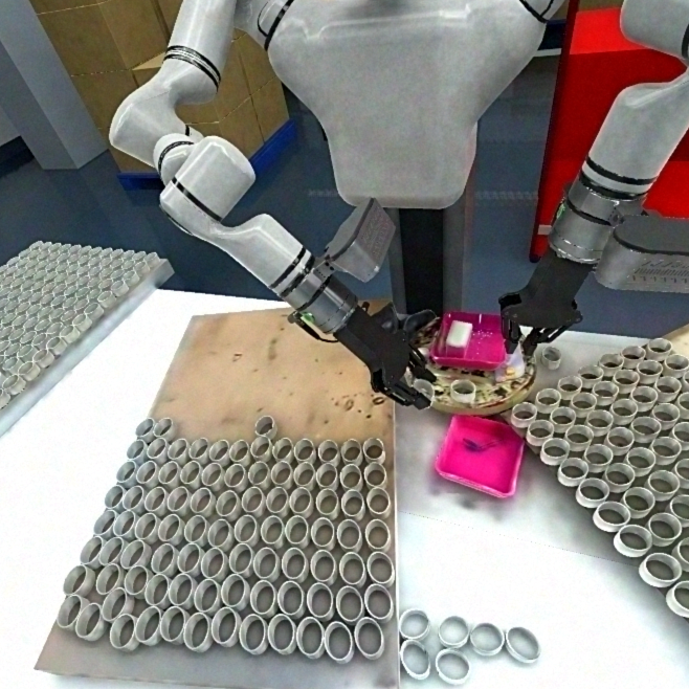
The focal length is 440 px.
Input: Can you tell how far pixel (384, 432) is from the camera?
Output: 24 inches
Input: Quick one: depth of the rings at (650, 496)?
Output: 19 inches
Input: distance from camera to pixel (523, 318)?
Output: 19 inches
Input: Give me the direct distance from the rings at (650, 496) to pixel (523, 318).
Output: 10 inches
